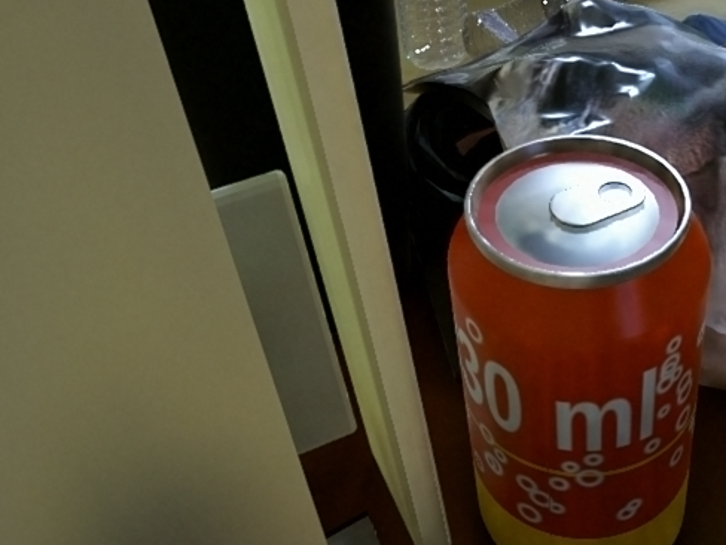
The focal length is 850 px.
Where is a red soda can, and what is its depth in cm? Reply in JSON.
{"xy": [542, 325], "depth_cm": 18.6}
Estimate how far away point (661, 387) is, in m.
0.20
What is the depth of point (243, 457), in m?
0.21
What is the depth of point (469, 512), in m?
0.28
